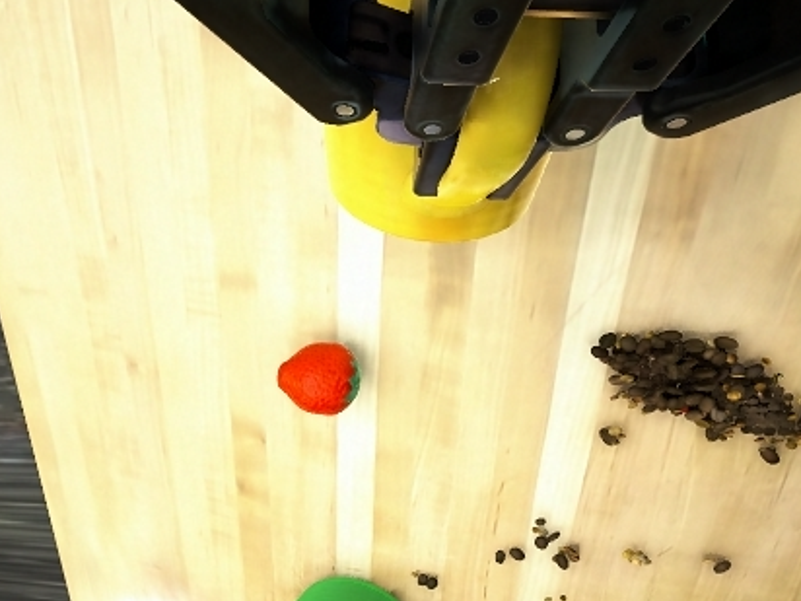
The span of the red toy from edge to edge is 2 inches.
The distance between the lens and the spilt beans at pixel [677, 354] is 12 inches.
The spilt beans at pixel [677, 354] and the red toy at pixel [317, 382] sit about 8 inches from each other.
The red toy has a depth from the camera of 13 inches.
